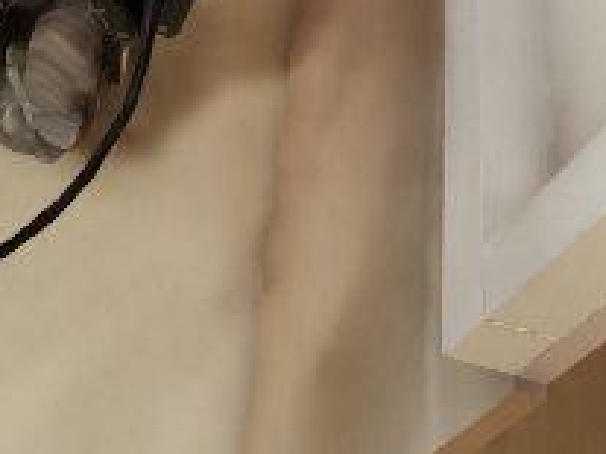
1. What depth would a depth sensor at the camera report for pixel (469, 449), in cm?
33.2 centimetres.
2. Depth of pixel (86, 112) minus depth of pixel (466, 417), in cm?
It's 24.8 centimetres deeper.
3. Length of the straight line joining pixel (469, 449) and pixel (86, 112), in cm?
Around 30.2 centimetres.
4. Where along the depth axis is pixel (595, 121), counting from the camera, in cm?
I'd say 29.4 centimetres.
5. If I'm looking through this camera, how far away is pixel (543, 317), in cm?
27.5 centimetres.
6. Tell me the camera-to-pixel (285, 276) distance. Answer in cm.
I'd estimate 53.8 centimetres.
